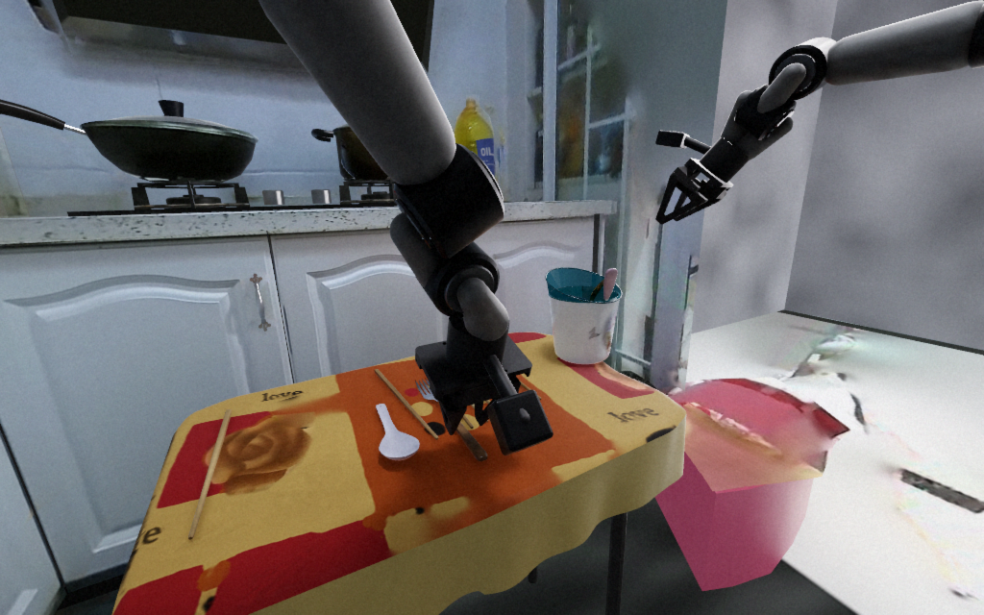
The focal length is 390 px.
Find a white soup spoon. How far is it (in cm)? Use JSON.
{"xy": [393, 447], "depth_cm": 43.6}
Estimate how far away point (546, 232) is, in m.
1.090
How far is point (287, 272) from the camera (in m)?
0.820
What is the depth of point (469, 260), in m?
0.289
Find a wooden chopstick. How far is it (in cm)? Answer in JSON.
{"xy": [198, 511], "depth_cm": 35.0}
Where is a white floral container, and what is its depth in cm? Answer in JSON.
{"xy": [575, 288], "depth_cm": 71.4}
